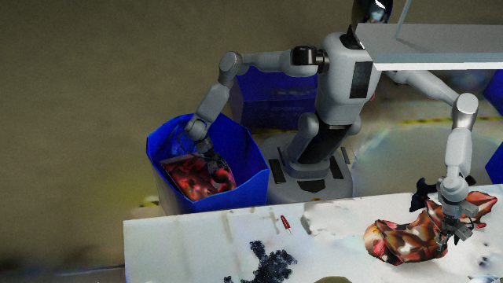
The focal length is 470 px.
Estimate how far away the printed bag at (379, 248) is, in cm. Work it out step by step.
Actual size ~ 17.5 cm
Edge pixels: (365, 229), (390, 264)
Size in the image = sqrt((390 - 365)**2 + (264 - 229)**2) = 43 px
Distance from the camera = focal length * actual size / size in the image = 470 * 17.5 / 43 = 191.3 cm
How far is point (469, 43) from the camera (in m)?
1.247
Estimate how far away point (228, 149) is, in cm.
245.5
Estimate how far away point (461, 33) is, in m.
1.283
